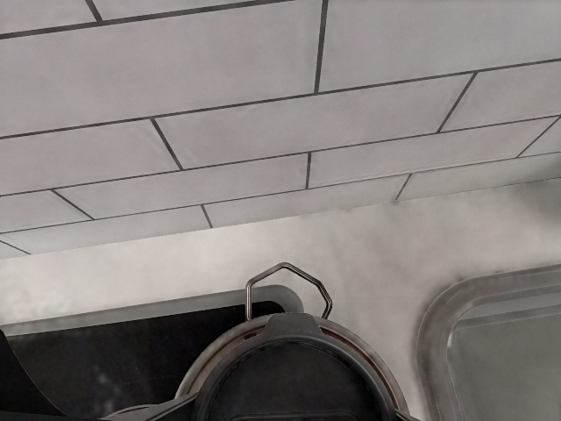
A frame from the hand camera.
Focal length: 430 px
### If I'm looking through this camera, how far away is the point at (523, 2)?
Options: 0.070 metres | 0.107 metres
0.107 metres

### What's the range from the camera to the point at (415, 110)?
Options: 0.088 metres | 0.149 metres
0.149 metres

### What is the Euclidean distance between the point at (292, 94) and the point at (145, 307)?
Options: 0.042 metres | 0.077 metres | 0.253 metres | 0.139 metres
0.139 metres

